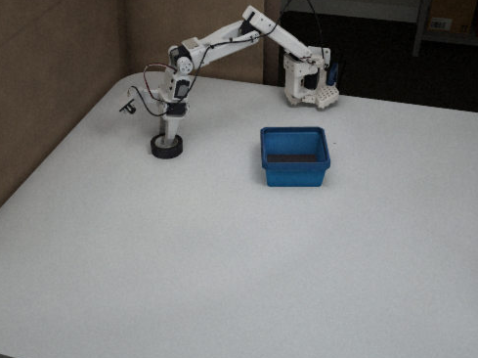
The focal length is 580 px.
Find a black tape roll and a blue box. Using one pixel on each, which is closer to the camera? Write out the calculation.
Black tape roll: pixel (158, 154), depth ≈ 105.0 cm
Blue box: pixel (307, 163), depth ≈ 94.4 cm
Compare the depths: 94.4 < 105.0
Closer to the camera: blue box
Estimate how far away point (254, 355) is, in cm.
72.7
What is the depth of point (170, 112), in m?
1.032
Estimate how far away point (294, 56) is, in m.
1.094
